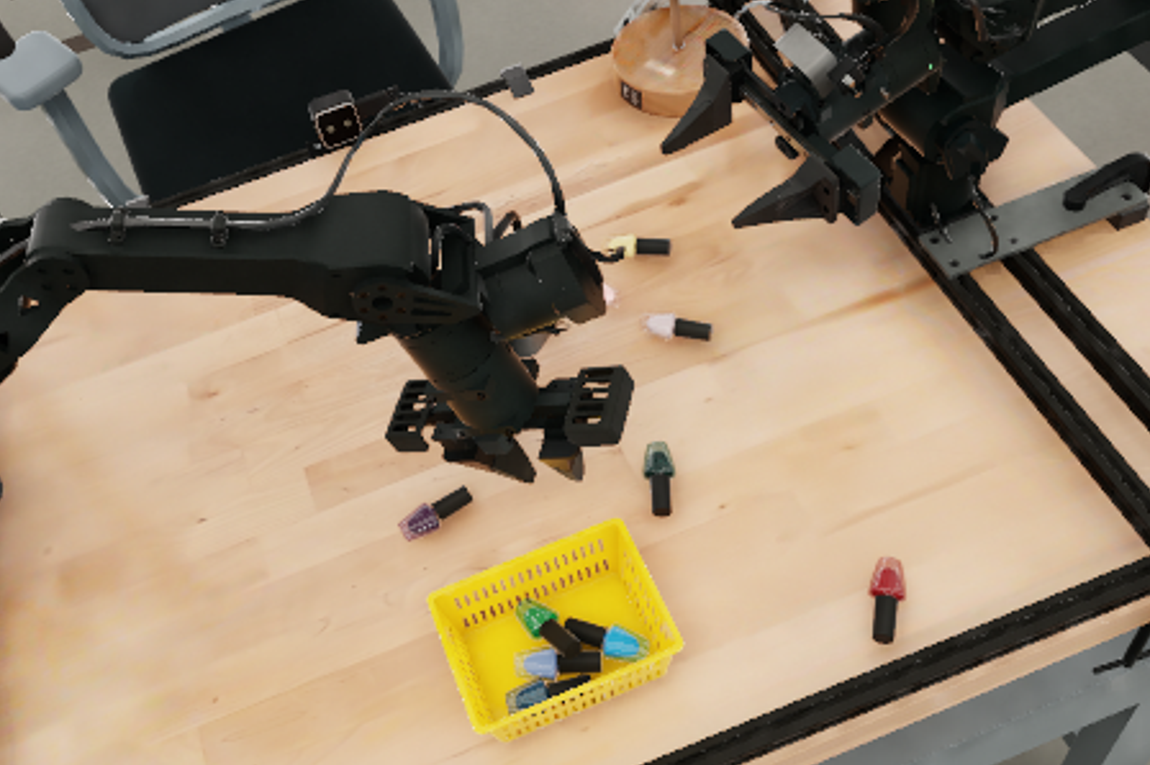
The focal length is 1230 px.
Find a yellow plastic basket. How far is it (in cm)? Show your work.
Pixel: (471, 653)
Opposite edges: (454, 673), (656, 589)
Size in the image = √((656 - 454)² + (673 - 589)²) = 219 px
True size ≈ 15.1 cm
Distance from the camera = focal length × true size / size in the image = 1230 × 15.1 / 219 = 84.8 cm
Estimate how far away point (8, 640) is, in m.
0.99
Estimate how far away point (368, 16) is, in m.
1.98
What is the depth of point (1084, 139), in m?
2.24
